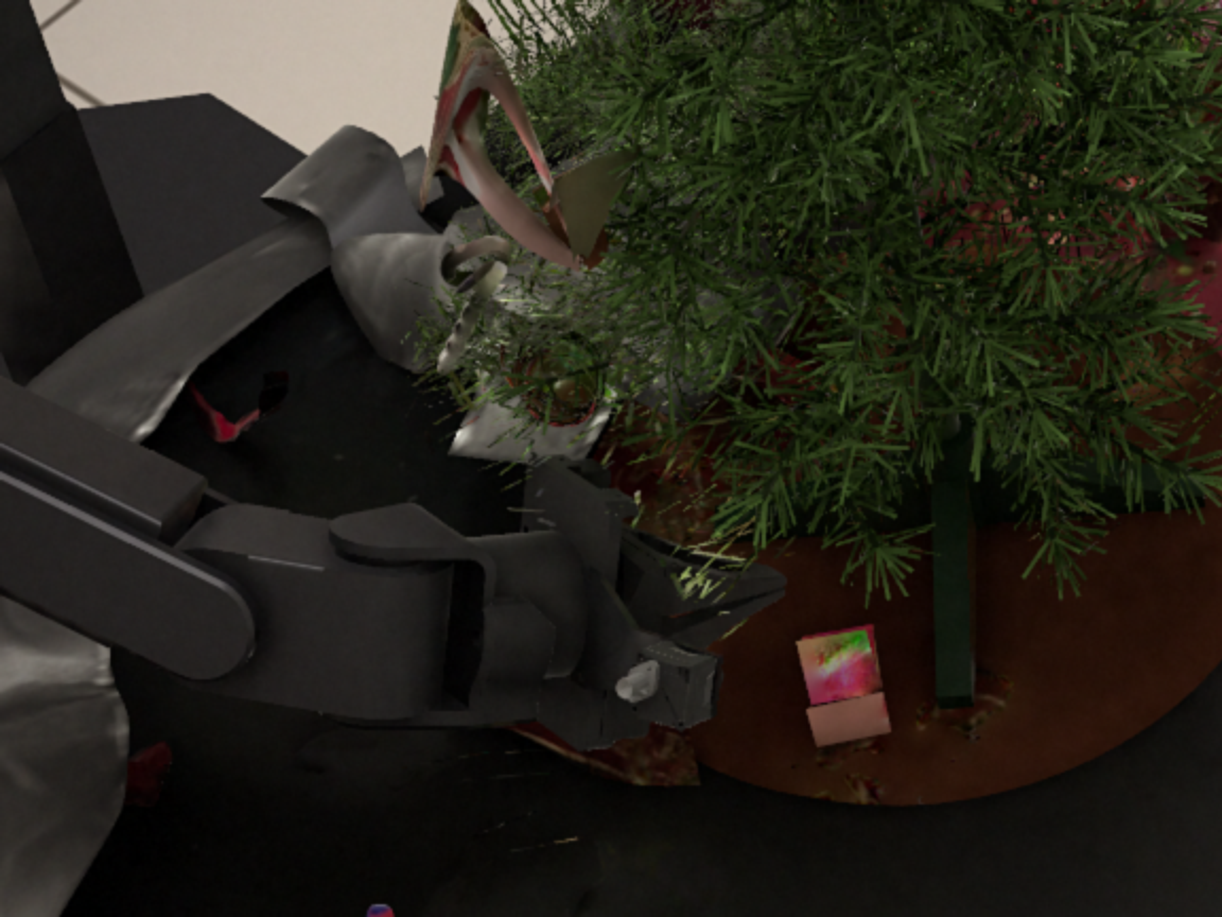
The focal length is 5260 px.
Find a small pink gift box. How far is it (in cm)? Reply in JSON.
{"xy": [836, 667], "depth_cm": 205.6}
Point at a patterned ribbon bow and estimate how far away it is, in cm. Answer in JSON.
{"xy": [459, 151], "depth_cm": 192.1}
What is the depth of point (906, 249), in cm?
197.6
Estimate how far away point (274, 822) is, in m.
2.096
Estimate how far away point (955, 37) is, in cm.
182.2
